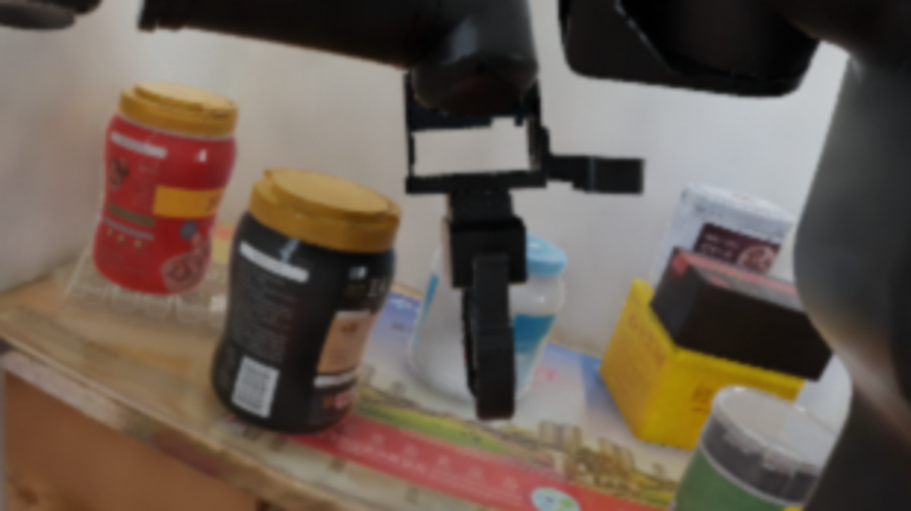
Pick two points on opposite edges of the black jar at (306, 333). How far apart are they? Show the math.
Actual span ≈ 12.2 cm
Edges: (223, 311), (367, 349)
Span in the image = √((367 − 223)² + (349 − 311)²) = 149 px
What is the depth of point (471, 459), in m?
0.62
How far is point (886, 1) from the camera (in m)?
0.18
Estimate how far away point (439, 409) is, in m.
0.70
